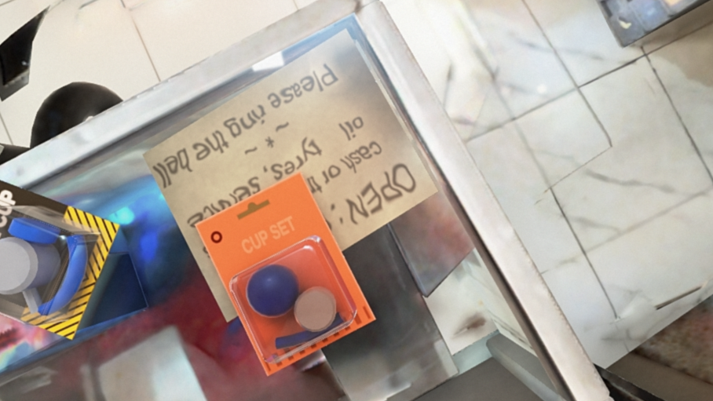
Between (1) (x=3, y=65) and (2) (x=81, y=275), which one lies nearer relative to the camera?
(2) (x=81, y=275)

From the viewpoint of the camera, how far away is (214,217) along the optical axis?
294mm

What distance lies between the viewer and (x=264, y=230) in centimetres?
29.4

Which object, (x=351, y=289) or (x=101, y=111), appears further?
(x=101, y=111)

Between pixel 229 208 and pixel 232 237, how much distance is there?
2.1 centimetres

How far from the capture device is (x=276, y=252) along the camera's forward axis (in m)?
0.29

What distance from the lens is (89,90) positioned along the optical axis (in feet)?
3.34

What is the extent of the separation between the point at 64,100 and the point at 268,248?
935mm

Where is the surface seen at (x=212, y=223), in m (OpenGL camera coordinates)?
(-0.106, -0.017, -0.294)

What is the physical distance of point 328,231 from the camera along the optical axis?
29.5 centimetres

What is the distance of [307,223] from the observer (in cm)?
29.5

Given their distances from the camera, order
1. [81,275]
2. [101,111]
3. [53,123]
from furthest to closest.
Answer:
[101,111]
[53,123]
[81,275]

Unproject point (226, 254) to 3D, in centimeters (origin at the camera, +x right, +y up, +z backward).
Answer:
(-9.5, -3.9, -29.2)

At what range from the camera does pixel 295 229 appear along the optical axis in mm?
294

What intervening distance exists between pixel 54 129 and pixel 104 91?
0.23 m

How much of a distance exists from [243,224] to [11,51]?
39.00 inches

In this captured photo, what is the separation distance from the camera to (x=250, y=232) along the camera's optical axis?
29.4cm
